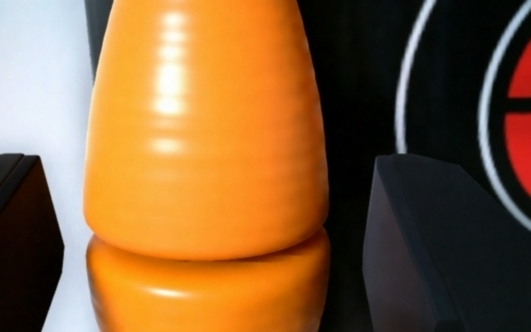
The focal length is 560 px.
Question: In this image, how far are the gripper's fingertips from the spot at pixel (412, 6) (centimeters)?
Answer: 4.6 centimeters

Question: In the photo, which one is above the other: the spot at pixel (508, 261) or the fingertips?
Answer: the fingertips

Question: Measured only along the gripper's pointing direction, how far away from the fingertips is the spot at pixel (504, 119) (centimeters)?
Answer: 1.5 centimeters

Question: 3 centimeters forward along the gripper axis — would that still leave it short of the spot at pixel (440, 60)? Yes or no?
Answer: no

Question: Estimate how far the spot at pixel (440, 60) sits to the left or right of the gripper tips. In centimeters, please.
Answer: 3.9 centimeters right

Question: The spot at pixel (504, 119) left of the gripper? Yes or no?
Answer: no

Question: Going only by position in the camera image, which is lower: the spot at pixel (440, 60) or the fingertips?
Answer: the fingertips

